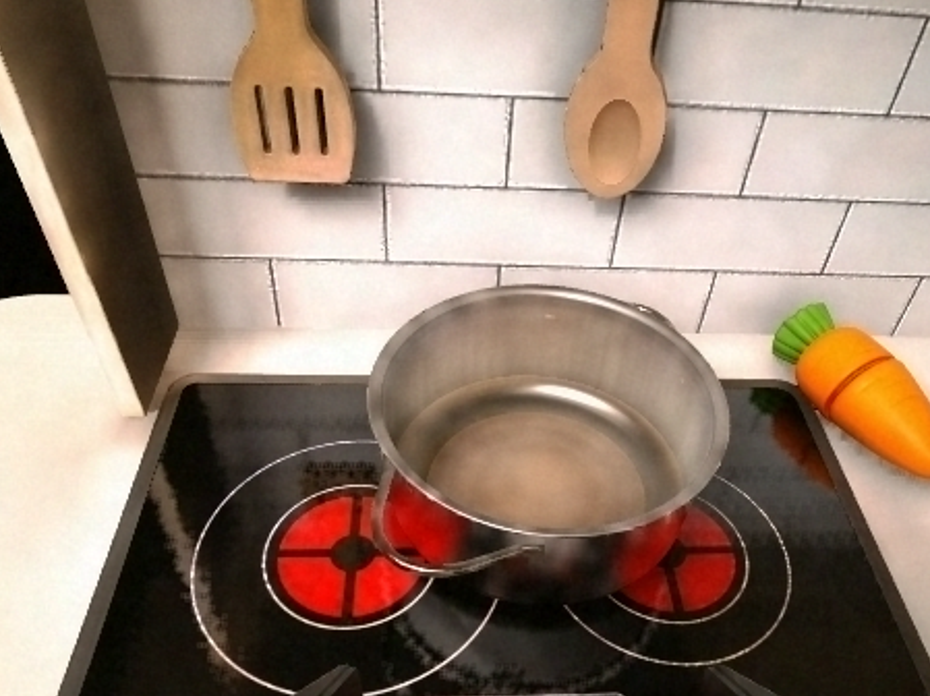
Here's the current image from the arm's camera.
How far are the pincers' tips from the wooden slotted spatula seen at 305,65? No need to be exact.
Straight-line range from the fingertips to the wooden slotted spatula: 22 cm.
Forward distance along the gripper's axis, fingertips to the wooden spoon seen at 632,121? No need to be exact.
The forward offset of the wooden spoon from the gripper's fingertips along the approach axis is 22 cm.
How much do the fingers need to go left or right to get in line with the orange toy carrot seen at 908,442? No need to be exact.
Compared with the fingertips, the orange toy carrot seen at 908,442 sits off to the side by 15 cm to the right.
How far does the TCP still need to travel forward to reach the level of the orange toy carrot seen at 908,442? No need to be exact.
Along the gripper's pointing direction, the orange toy carrot seen at 908,442 lies ahead of the fingertips by 17 cm.
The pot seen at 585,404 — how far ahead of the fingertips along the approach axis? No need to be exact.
In the pointing direction, the distance still to close between the jaws and the pot is 20 cm.
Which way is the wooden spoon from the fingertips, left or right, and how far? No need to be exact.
The side-to-side move that centers the gripper on the wooden spoon is 4 cm to the right.
